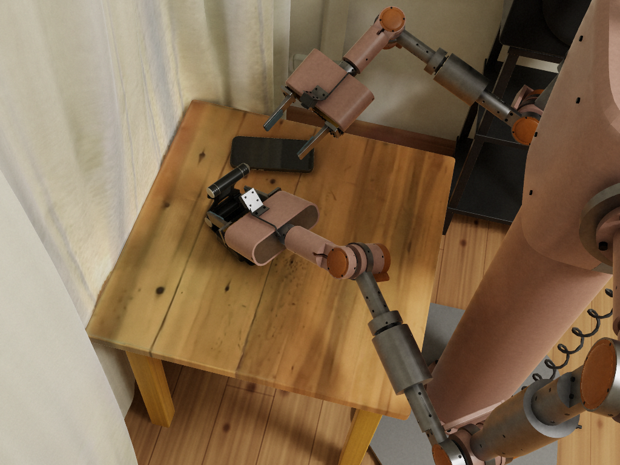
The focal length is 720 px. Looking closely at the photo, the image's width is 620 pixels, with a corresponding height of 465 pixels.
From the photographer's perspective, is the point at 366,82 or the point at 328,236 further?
the point at 366,82

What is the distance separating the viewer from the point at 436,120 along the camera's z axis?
2098 millimetres

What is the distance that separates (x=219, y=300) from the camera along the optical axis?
127.5cm

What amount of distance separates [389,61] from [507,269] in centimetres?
93.4

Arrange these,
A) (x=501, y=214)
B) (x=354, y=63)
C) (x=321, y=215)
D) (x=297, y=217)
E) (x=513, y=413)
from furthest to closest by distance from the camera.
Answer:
1. (x=501, y=214)
2. (x=321, y=215)
3. (x=354, y=63)
4. (x=297, y=217)
5. (x=513, y=413)

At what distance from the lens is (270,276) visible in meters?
1.308

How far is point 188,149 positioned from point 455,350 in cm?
68.8

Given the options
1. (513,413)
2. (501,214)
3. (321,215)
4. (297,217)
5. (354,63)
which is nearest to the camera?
(513,413)

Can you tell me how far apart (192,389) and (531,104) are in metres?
1.023

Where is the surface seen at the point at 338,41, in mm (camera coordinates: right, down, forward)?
(76, -513, 1934)

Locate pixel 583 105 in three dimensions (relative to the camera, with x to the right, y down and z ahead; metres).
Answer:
(0.315, -0.146, 0.827)

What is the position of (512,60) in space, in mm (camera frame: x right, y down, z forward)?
(420, -357, 1493)

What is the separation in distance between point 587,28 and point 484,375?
2.522ft

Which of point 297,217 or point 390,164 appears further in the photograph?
point 390,164

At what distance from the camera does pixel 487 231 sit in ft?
6.791

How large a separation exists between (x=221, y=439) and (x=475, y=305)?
2.340 ft

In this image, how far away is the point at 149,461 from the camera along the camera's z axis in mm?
1658

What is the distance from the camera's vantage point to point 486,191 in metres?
1.979

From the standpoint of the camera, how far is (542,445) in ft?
2.731

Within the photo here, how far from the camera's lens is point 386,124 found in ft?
7.082

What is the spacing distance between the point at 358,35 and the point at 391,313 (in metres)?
1.053

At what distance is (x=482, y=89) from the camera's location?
1.324m

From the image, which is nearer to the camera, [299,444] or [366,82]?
[299,444]
